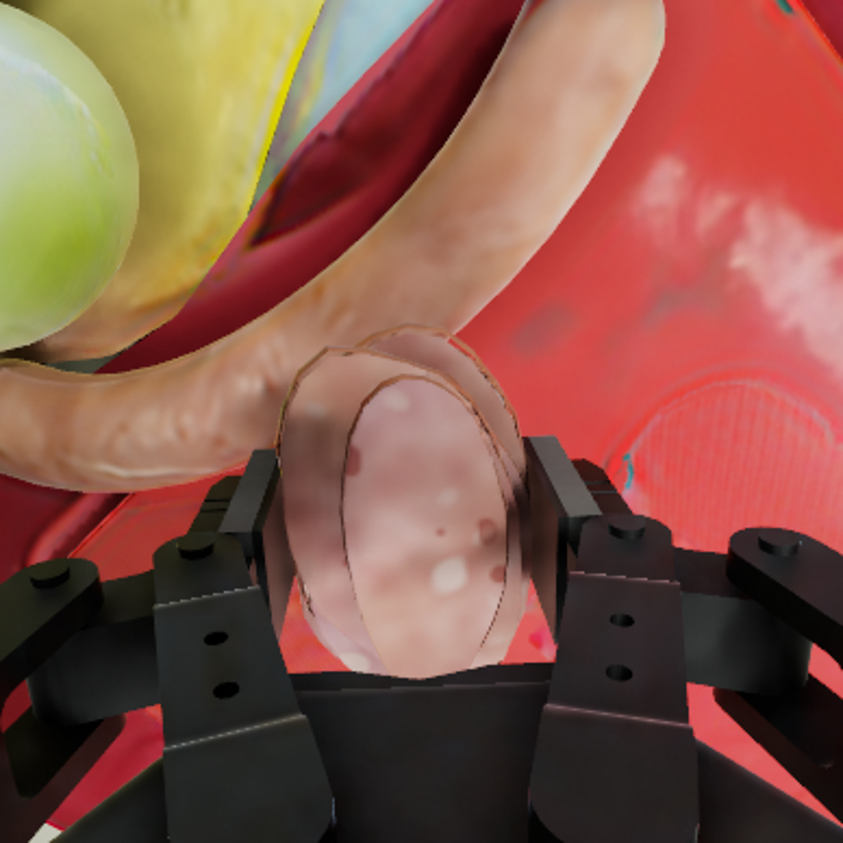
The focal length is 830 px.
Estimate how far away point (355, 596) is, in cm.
14.3
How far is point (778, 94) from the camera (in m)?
0.196
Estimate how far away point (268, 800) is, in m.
0.062
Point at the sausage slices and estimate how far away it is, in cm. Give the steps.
Position in the image: (409, 481)
Edge pixels: (341, 525), (507, 525)
Apparent span = 507 - 341 = 166 px
True span: about 2.7 cm
Distance = focal length * true span / apparent span = 830 * 2.7 / 166 = 13.5 cm
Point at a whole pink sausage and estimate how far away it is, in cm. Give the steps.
Position in the image: (109, 444)
Edge pixels: (27, 482), (664, 39)
Apparent span = sqrt((664 - 27)^2 + (482 - 39)^2) = 776 px
True span: about 17.8 cm
Distance = focal length * true span / apparent span = 830 * 17.8 / 776 = 19.0 cm
